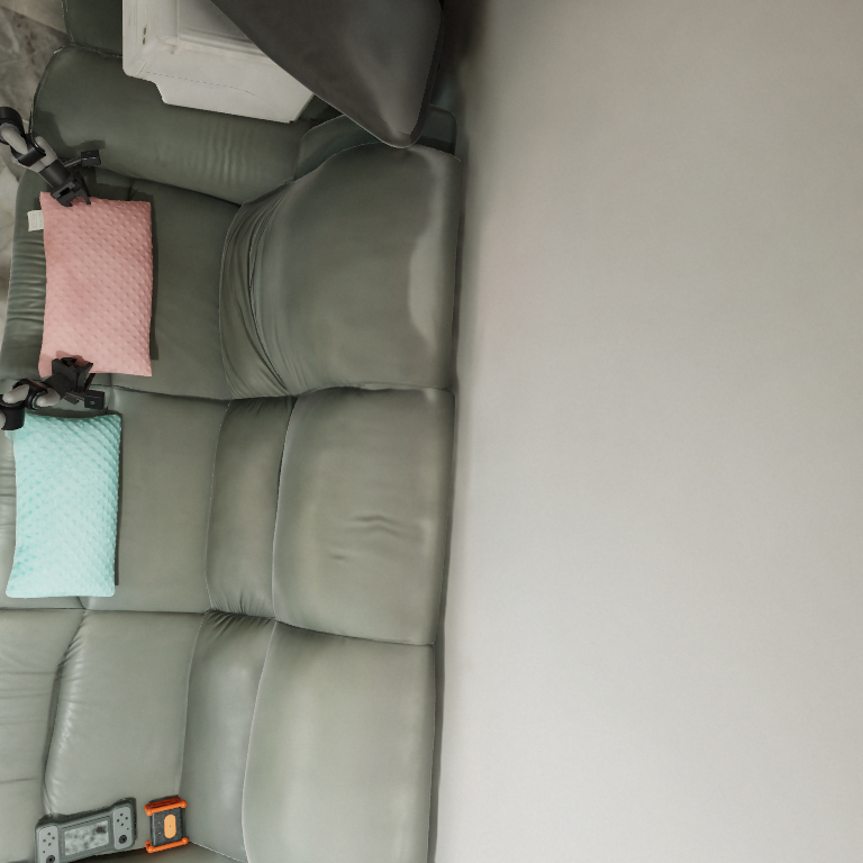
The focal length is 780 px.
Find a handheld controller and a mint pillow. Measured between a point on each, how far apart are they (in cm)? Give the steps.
Handheld controller: pixel (92, 830), depth: about 181.5 cm
Mint pillow: pixel (61, 480), depth: about 181.4 cm
Offset across the image: about 81.8 cm
Depth offset = 181.5 - 181.4 = 0.1 cm
Total distance = sqrt(offset across the image^2 + depth offset^2) = sqrt(81.8^2 + 0.1^2) = 81.8 cm
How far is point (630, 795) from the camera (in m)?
1.10
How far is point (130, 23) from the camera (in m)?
1.73
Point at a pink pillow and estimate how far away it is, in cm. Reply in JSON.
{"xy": [93, 281], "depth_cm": 183.9}
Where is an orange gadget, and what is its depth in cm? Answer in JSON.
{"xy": [159, 815], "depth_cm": 187.9}
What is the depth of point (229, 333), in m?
2.05
